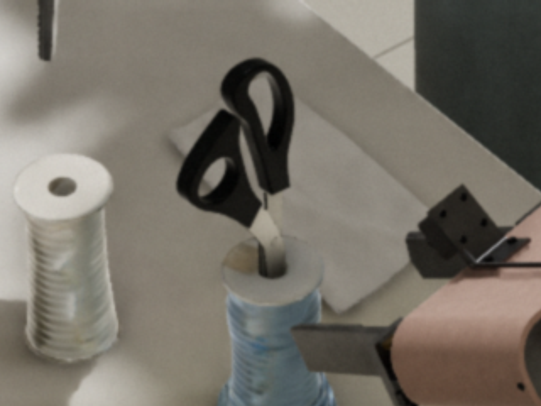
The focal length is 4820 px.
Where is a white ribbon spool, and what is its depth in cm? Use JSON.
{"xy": [56, 327], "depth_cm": 259.6}
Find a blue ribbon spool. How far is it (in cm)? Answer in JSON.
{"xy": [259, 405], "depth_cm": 254.0}
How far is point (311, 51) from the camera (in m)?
2.792
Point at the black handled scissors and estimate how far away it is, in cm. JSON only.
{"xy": [271, 176], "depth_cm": 245.0}
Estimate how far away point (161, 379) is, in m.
2.598
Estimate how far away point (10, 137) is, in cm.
274.6
